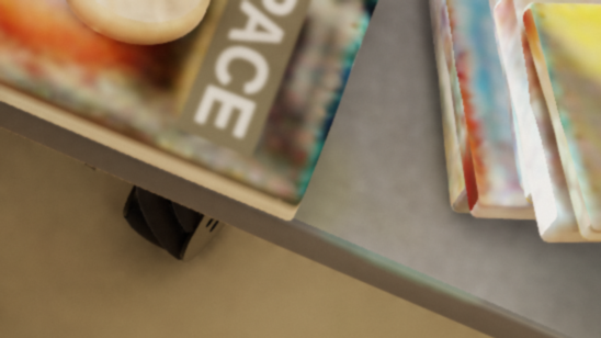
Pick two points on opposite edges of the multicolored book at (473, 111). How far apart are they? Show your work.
Real size ≈ 2.7 cm
Opposite edges: (454, 116), (506, 105)
Apparent size = √((506 − 454)² + (116 − 105)²) = 53 px
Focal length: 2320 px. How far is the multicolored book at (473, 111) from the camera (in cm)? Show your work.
Distance = focal length × real size ÷ apparent size = 2320 × 2.7 ÷ 53 = 118.2 cm
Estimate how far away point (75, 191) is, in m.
2.02
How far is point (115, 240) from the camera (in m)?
2.01
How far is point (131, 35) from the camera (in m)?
1.12
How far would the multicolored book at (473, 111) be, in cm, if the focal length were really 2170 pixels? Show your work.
Distance = focal length × real size ÷ apparent size = 2170 × 2.7 ÷ 53 = 110.5 cm
